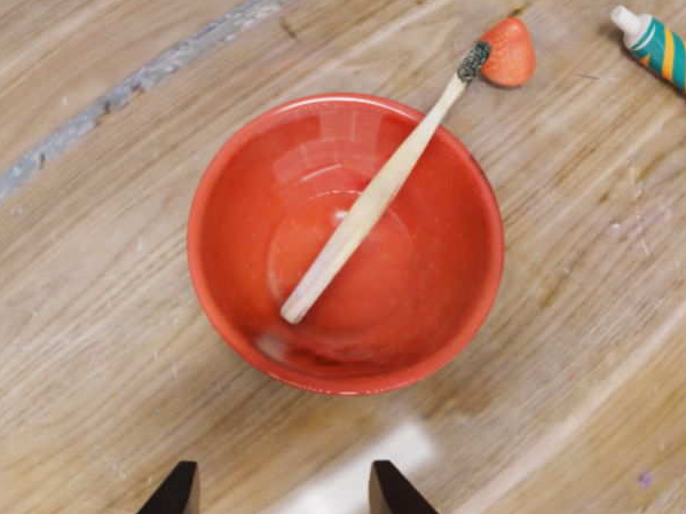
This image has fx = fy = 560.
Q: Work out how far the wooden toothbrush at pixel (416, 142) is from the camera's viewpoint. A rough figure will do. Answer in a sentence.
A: Seen from the camera, the wooden toothbrush at pixel (416, 142) lies at a depth of 30cm.
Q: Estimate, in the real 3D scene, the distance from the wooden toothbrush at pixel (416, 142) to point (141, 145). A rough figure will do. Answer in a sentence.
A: The wooden toothbrush at pixel (416, 142) and point (141, 145) are 18cm apart.
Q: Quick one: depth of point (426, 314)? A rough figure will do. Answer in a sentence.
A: Measured from the camera, point (426, 314) is 31cm away.
